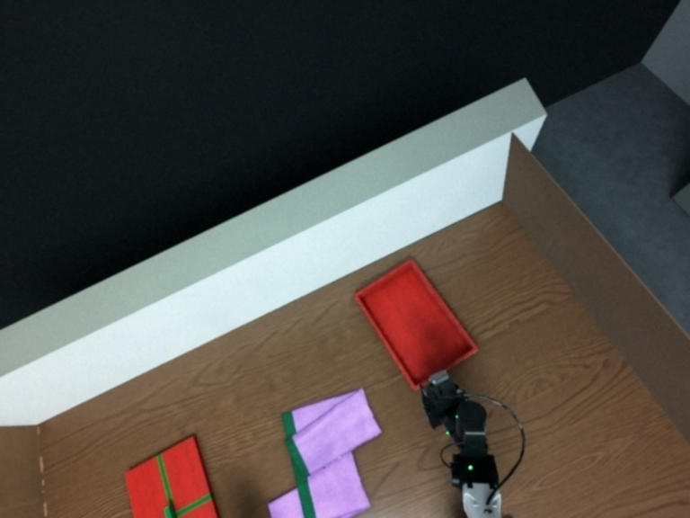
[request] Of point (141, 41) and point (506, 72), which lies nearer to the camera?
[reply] Looks like point (141, 41).
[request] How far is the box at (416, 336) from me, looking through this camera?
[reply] The depth is 1110 millimetres.
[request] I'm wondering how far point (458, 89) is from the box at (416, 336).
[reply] roughly 1200 millimetres
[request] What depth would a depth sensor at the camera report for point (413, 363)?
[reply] It's 1085 millimetres away.
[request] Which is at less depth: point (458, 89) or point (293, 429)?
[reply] Point (293, 429) is closer.
